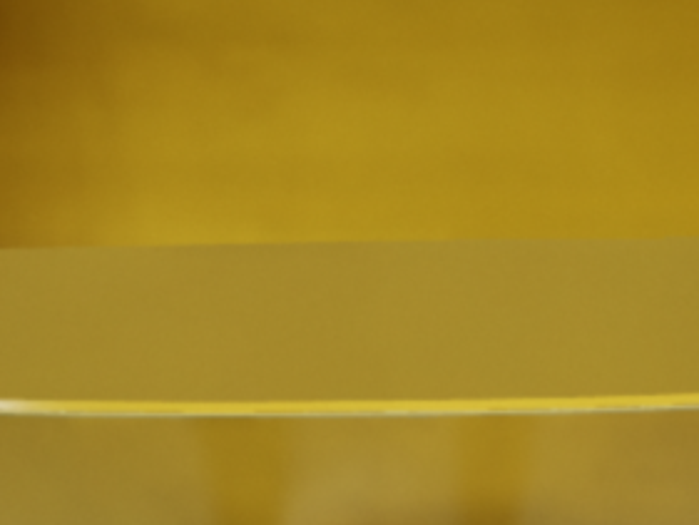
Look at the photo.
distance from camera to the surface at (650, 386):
10.7 centimeters
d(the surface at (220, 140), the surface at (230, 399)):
11.7 centimeters
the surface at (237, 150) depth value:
21.8 centimeters
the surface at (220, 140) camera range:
22.0 centimeters
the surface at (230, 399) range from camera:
10.8 centimeters
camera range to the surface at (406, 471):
11.7 centimeters
